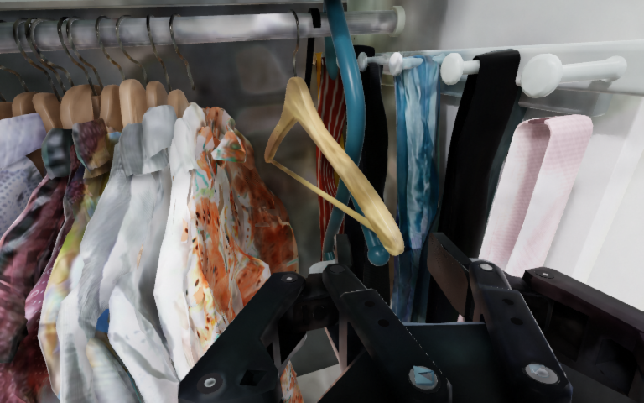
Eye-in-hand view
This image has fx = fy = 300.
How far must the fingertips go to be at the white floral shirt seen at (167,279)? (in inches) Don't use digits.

Eight inches.

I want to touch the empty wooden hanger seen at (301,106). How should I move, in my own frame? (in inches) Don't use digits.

Three inches left / three inches up / nine inches forward.

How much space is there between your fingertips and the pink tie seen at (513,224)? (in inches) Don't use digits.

Four inches.

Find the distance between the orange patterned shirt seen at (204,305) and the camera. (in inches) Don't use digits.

Ten inches.

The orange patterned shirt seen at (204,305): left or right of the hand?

Left.

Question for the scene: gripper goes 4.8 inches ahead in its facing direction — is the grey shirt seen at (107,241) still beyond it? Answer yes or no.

No.

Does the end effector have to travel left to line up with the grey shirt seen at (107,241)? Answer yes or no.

Yes.

